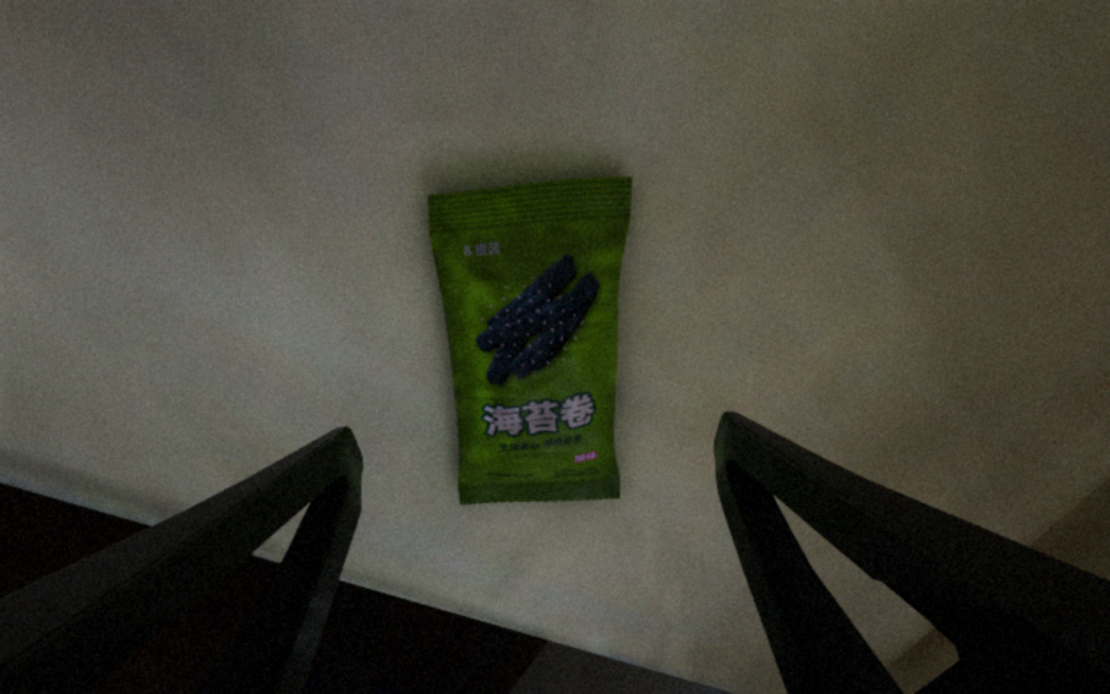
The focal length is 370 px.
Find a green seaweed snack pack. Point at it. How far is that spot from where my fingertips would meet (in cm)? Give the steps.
Where the fingertips would meet: at (537, 441), depth ≈ 9.8 cm
Green seaweed snack pack: at (513, 266), depth ≈ 13.9 cm
Ahead = object depth - fingertip depth = 13.9 - 9.8 = 4.1 cm
Right of the fingertips ≈ -1.1 cm
Down from the fingertips ≈ -5.5 cm
Distance = √(ahead² + right² + down²) = √(4.1² + (-1.1)² + (-5.5)²) = 6.9 cm
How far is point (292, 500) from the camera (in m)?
0.072
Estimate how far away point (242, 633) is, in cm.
7.2
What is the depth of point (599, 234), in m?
0.144
